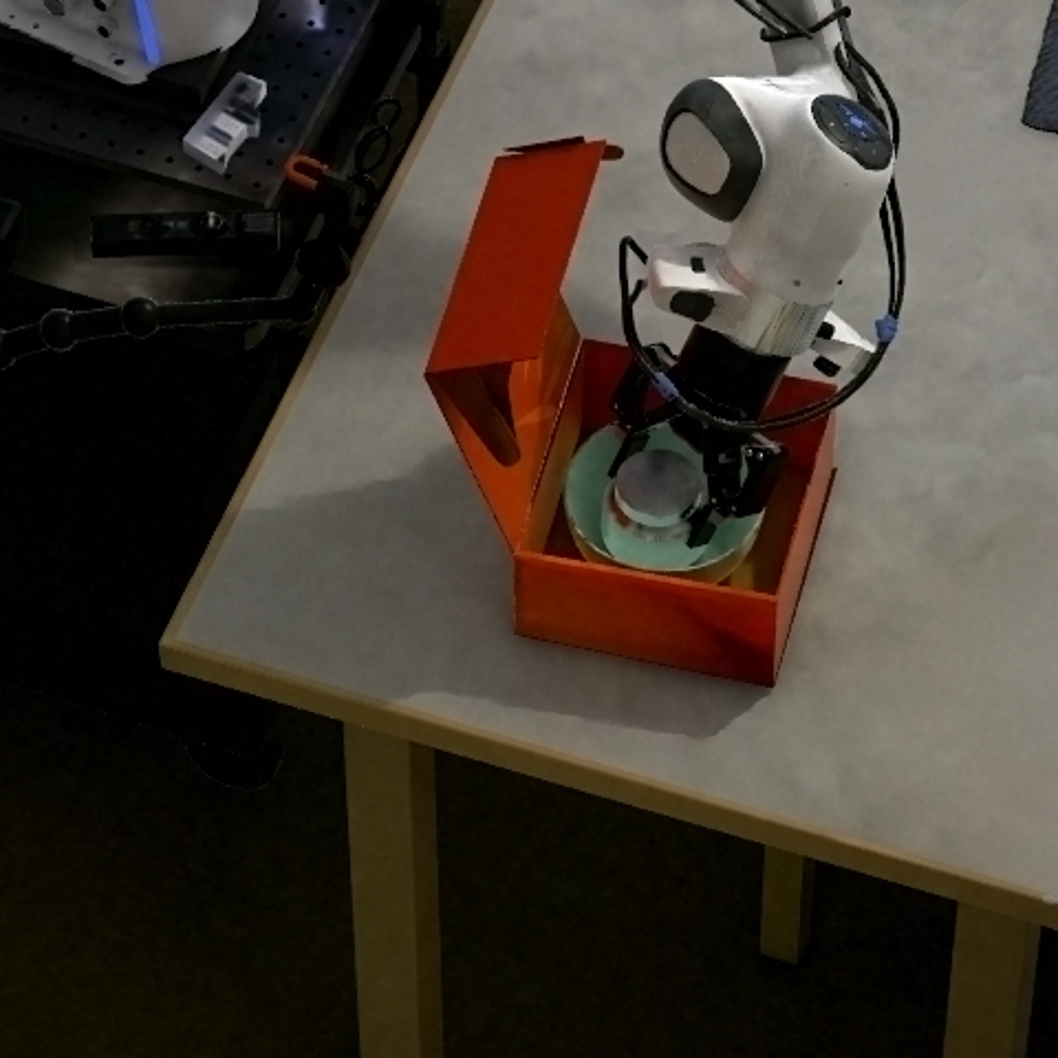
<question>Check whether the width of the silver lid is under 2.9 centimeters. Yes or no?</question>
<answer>no</answer>
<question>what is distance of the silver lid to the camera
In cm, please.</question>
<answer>420</answer>
